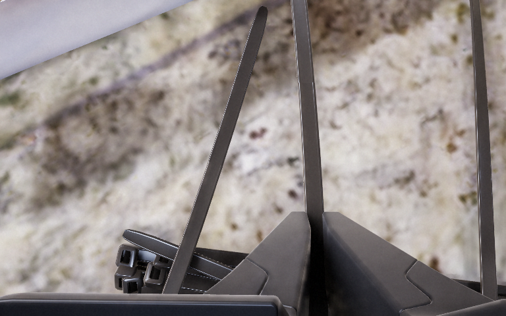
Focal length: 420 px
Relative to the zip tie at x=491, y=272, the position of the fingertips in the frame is higher.
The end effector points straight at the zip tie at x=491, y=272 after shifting 2 in to the right and 1 in down.
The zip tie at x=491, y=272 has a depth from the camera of 5 in.
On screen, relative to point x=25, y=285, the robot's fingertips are higher.
